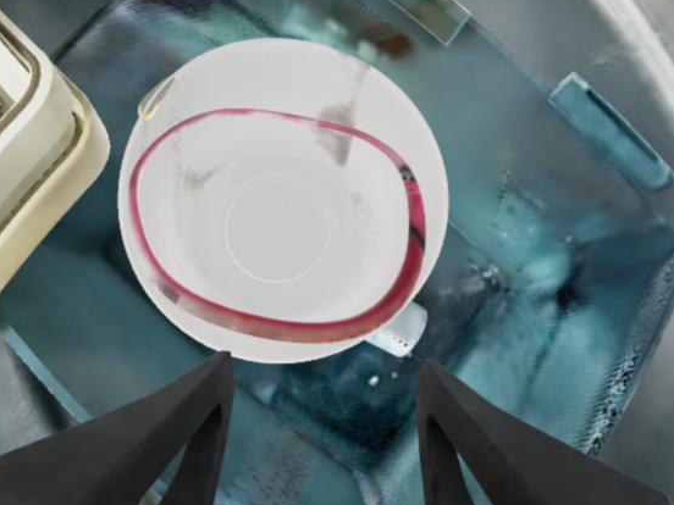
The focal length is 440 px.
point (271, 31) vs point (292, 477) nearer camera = point (292, 477)
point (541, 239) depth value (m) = 0.223
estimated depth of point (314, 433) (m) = 0.234
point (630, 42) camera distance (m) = 0.157
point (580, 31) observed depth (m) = 0.177
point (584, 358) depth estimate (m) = 0.179
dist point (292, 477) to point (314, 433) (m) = 0.052
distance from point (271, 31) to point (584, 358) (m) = 0.237
